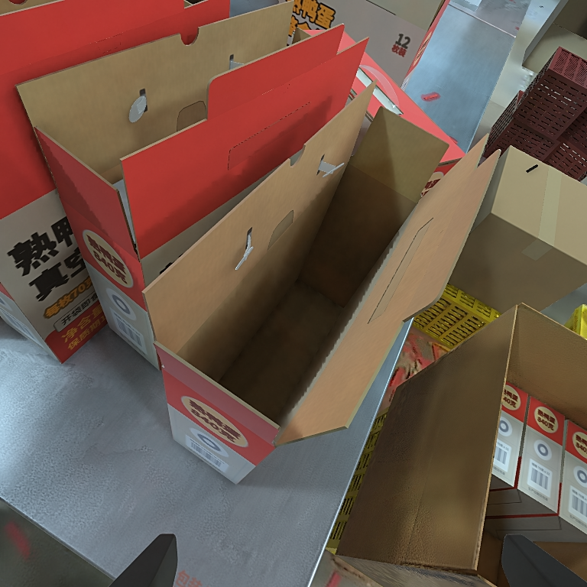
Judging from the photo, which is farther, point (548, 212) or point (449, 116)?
point (548, 212)

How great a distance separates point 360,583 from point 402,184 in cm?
114.3

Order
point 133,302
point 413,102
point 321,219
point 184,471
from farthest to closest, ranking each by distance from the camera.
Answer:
point 413,102 → point 321,219 → point 184,471 → point 133,302

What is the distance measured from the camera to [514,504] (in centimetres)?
78.1

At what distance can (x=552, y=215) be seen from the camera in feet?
3.952

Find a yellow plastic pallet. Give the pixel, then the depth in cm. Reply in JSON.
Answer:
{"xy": [487, 318], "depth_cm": 135.7}

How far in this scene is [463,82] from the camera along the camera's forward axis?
107.4cm

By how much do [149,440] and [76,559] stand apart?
0.821 meters

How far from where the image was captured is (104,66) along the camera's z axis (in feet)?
0.816

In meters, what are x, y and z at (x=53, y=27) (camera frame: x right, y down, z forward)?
(-0.140, -0.155, 0.218)

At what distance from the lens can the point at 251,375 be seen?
0.468 m

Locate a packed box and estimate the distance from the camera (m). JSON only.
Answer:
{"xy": [536, 479], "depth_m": 0.745}

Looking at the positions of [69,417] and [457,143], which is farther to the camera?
[457,143]

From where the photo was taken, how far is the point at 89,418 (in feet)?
1.321

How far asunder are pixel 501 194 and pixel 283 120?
1137 millimetres

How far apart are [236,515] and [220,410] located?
0.744 feet

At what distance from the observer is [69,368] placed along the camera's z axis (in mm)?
425

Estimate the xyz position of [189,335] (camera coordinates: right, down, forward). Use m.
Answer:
(-0.067, 0.027, 0.239)

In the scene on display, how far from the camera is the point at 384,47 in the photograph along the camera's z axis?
66.5 cm

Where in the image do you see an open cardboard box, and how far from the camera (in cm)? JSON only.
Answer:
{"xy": [287, 293], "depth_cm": 54.6}
